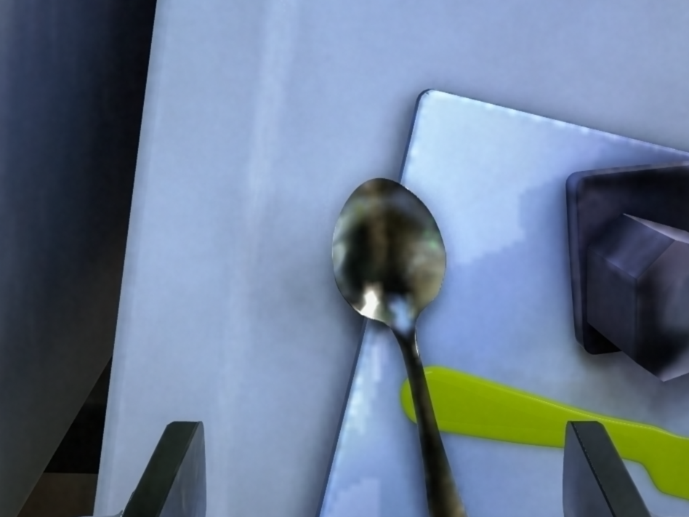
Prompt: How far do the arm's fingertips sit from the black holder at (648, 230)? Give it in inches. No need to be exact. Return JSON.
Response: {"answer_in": 5}

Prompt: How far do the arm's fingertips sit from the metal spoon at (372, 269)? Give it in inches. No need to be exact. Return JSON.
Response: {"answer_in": 4}

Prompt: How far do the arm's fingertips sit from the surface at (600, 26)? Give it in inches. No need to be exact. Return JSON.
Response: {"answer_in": 6}

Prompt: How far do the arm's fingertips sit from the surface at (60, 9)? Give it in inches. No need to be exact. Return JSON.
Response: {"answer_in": 11}

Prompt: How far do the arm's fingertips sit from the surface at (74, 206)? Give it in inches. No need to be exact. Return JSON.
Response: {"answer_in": 13}

